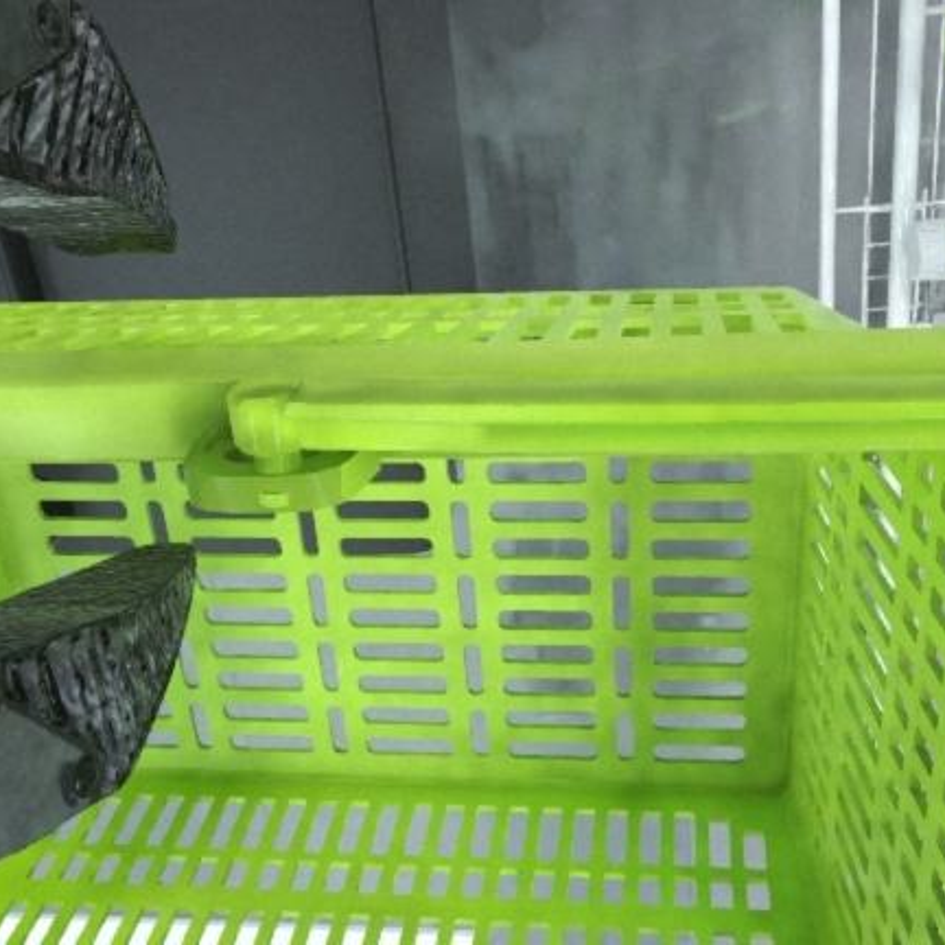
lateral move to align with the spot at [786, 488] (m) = right 0.126
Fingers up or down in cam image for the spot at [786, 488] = down
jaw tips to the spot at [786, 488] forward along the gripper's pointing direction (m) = 0.160
